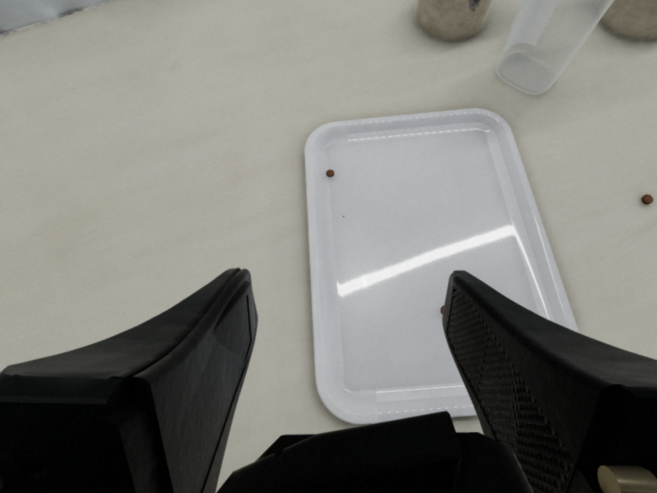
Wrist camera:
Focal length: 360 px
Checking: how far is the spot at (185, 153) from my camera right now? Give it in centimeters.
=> 35.8 centimeters
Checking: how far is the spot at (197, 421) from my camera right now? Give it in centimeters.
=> 7.5 centimeters
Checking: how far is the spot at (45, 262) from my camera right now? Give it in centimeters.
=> 33.0 centimeters
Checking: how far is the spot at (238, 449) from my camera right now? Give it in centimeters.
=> 26.9 centimeters
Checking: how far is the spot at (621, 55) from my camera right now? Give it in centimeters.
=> 35.9 centimeters
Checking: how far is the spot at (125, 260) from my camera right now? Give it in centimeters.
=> 32.4 centimeters
